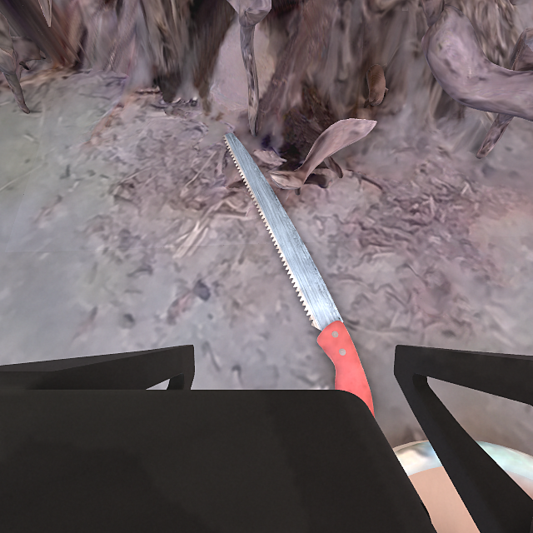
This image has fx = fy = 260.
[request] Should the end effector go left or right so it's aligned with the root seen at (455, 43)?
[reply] right
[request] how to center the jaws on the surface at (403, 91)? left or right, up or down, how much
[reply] right 0.176 meters; up 0.247 meters
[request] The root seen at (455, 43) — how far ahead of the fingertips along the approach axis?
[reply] 0.207 meters
